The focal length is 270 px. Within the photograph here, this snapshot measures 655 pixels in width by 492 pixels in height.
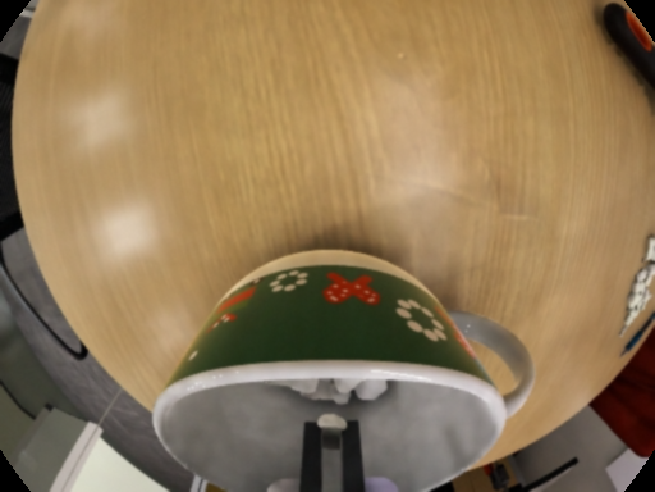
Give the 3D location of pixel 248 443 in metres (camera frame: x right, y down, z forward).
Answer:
(-0.040, 0.101, 0.105)

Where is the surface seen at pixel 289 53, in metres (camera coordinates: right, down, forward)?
(-0.017, -0.087, 0.098)

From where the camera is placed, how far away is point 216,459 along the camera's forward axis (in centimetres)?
8.4

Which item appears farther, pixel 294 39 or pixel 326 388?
pixel 326 388

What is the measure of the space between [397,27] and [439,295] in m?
0.144

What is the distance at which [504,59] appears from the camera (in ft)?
0.307

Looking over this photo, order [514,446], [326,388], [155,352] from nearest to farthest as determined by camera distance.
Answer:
[326,388], [155,352], [514,446]

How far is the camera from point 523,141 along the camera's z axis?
0.109 meters

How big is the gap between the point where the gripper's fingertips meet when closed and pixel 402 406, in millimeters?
52

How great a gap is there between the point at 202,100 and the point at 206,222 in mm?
62

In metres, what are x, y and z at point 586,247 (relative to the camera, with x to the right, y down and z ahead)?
(0.195, 0.001, 0.132)

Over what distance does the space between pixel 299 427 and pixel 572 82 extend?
0.893ft

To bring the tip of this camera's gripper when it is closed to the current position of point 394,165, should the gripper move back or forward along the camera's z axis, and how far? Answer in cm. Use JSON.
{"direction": "forward", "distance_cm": 2.2}

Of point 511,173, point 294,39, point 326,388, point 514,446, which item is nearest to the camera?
point 294,39

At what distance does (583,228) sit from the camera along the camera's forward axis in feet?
0.416

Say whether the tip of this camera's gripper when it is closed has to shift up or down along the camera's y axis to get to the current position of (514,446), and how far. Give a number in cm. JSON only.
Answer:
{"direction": "down", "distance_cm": 22.5}

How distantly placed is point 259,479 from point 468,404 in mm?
103

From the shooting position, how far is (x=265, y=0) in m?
0.086

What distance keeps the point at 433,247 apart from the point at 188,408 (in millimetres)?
136

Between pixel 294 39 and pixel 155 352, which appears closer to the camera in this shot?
pixel 294 39

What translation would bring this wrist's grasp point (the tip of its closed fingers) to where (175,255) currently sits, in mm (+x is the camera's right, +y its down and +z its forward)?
(-87, -75, 38)

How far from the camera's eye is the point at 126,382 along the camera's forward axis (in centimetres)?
18.2

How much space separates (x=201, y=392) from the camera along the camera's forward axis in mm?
93

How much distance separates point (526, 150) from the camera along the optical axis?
111mm

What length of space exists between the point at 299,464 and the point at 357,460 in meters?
0.059

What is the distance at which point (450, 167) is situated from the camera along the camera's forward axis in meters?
0.117

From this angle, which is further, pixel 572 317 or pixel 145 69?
pixel 572 317
